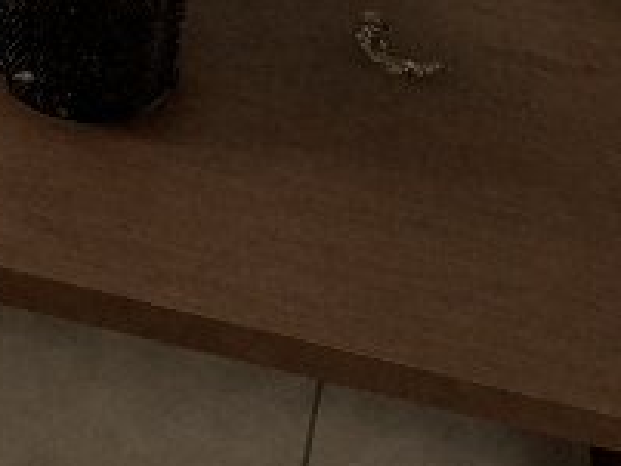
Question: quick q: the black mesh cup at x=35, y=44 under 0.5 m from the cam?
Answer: Yes

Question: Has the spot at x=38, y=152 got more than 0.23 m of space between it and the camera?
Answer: Yes

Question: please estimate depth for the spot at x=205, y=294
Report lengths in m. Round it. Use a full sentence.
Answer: As far as I can tell, the spot at x=205, y=294 is 0.41 m from the camera.

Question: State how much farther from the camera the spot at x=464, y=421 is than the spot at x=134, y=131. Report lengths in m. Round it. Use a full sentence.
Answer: The camera's distance to the spot at x=464, y=421 is greater than its distance to the spot at x=134, y=131 by 0.82 m.

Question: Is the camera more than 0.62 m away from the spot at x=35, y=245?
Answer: No

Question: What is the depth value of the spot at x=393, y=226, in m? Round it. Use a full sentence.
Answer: The z-distance from the camera to the spot at x=393, y=226 is 0.45 m.

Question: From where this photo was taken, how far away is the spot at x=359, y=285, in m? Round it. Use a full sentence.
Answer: As far as I can tell, the spot at x=359, y=285 is 0.43 m from the camera.

